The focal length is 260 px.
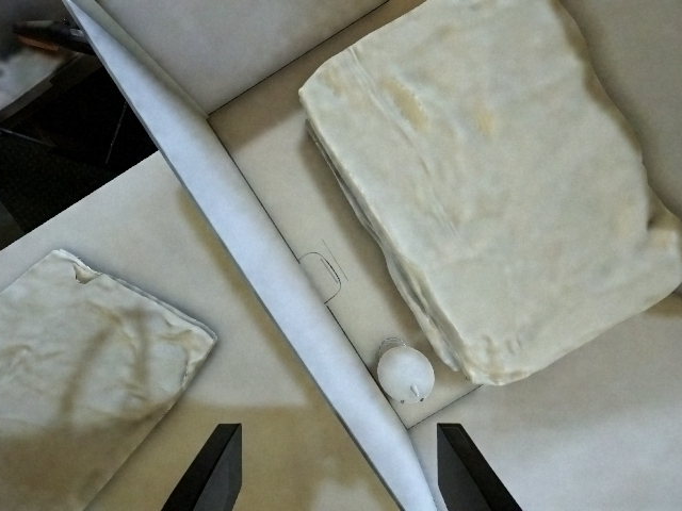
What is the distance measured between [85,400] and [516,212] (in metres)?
0.428

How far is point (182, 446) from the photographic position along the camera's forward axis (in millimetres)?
277

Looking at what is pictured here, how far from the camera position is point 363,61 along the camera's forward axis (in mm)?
194

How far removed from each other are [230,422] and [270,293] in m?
0.227

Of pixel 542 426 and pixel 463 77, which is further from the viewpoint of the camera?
pixel 542 426

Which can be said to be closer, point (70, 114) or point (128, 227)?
point (128, 227)

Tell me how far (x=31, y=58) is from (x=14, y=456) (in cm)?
44.3

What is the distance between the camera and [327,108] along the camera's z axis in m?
0.194

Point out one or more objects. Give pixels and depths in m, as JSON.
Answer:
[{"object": "cream towel", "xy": [472, 118], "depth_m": 0.201}]

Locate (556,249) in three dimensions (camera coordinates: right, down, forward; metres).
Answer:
(0.170, -0.004, 0.213)

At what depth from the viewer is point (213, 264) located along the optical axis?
0.857 ft

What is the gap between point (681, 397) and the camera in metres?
0.192

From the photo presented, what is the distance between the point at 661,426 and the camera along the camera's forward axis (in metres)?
0.184

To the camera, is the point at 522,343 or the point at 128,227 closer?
the point at 522,343

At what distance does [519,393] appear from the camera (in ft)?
0.841

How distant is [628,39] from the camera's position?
0.633 feet

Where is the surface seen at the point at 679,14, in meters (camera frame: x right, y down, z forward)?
(0.206, -0.147, 0.167)

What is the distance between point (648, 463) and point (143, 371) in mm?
394
